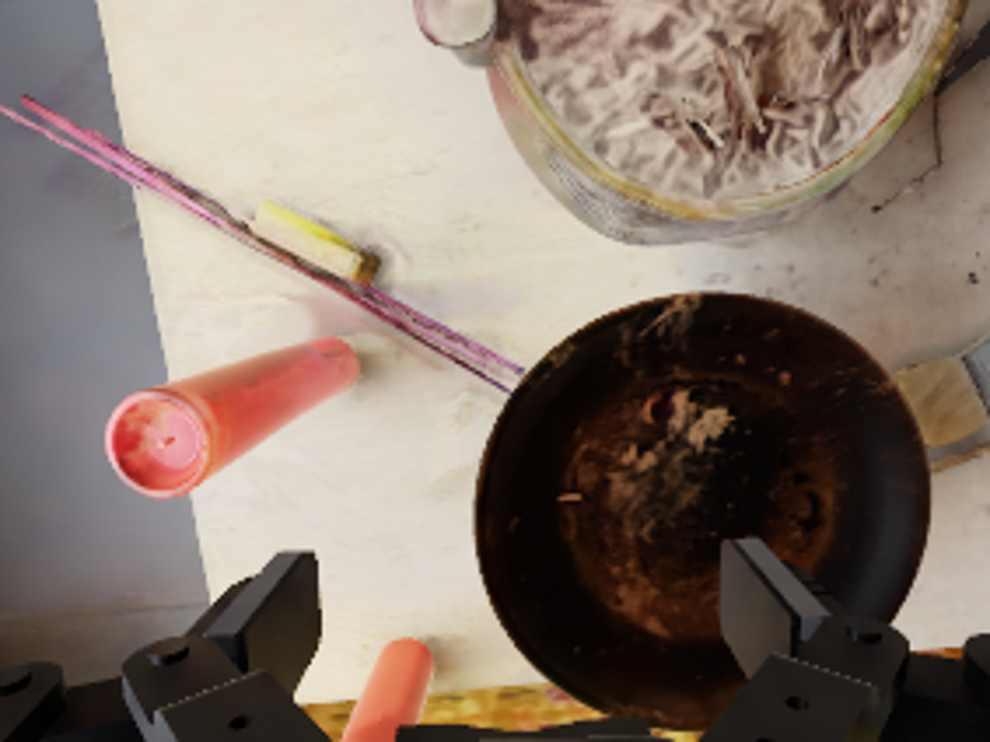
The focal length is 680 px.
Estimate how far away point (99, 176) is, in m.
0.877
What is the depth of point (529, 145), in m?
0.286
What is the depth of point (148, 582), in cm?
96.1
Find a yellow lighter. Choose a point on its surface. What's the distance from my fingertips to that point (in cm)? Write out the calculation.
Where the fingertips would meet: at (521, 576), depth ≈ 15.0 cm
Yellow lighter: at (344, 260), depth ≈ 39.4 cm
Forward = object depth − fingertip depth = 39.4 − 15.0 = 24.4 cm
Right of the fingertips ≈ -10.9 cm
Down from the fingertips ≈ -11.8 cm
Straight-line distance = √(forward² + right² + down²) = √(24.4² + (-10.9)² + (-11.8)²) = 29.2 cm
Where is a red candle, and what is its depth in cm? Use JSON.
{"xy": [285, 383], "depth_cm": 30.1}
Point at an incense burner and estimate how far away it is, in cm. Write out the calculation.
Location: (606, 1)
Opposite edges: (426, 42), (957, 42)
Size in pixels = 957 − 426 = 531 px
Actual size ≈ 18.8 cm
Distance from the camera = focal length × actual size / size in pixels = 680 × 18.8 / 531 = 24.1 cm
